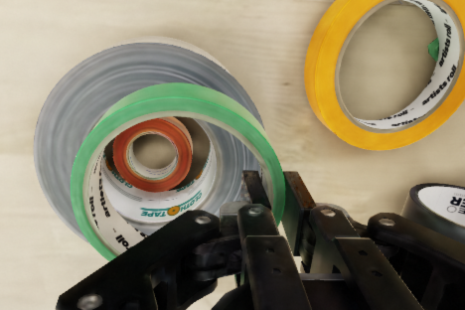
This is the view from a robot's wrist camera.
fingertips → the red tape at 149,176:
0.116 m
pre-approach end effector alignment for the orange tape at 442,0:
Right 0.108 m; up 0.078 m
